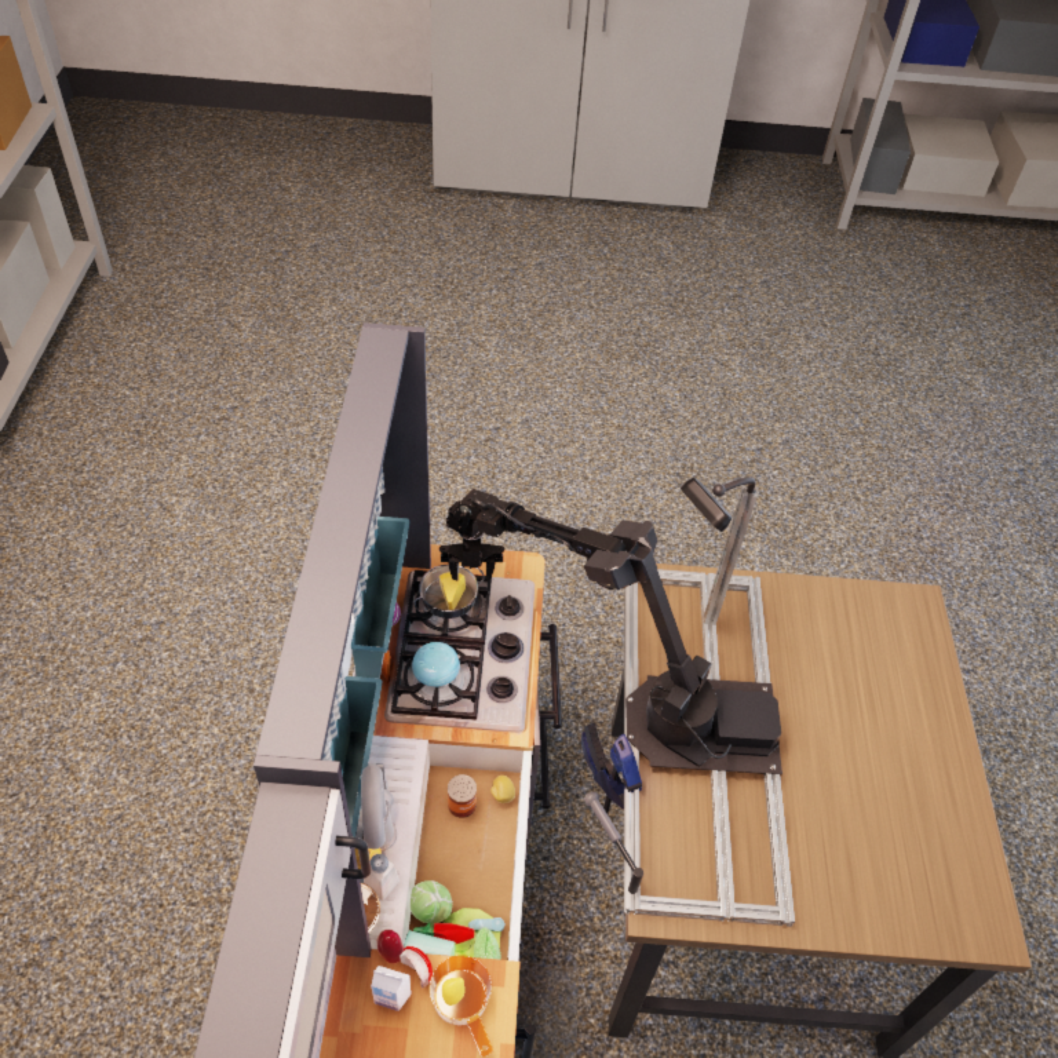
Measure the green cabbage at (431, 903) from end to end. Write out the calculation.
Actual size ≈ 5.6 cm
Edge pixels: (431, 880), (431, 921)
Apparent size = 921 − 880 = 41 px
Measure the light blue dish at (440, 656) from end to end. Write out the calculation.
Actual size ≈ 7.4 cm
Edge pixels: (412, 664), (459, 664)
Apparent size = 459 − 412 = 47 px
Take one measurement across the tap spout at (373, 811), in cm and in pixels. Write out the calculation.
Actual size ≈ 10.4 cm
Edge pixels: (370, 764), (376, 848)
Apparent size = √((376 − 370)² + (848 − 764)²) = 84 px
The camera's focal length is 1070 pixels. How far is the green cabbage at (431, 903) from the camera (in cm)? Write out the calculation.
Distance from the camera = focal length × actual size / apparent size = 1070 × 5.6 / 41 = 146.1 cm
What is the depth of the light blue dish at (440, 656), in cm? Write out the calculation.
Distance from the camera = focal length × actual size / apparent size = 1070 × 7.4 / 47 = 168.5 cm
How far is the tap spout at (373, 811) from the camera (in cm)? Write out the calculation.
Distance from the camera = focal length × actual size / apparent size = 1070 × 10.4 / 84 = 132.5 cm
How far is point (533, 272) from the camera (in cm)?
330.0
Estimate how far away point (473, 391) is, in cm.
293.7
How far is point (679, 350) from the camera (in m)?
3.096
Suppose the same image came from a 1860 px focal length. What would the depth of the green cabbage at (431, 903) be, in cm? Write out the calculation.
Distance from the camera = focal length × actual size / apparent size = 1860 × 5.6 / 41 = 254.0 cm
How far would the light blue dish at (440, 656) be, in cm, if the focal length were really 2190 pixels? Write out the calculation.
Distance from the camera = focal length × actual size / apparent size = 2190 × 7.4 / 47 = 344.8 cm
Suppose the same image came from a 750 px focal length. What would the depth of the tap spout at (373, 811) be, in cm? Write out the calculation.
Distance from the camera = focal length × actual size / apparent size = 750 × 10.4 / 84 = 92.9 cm
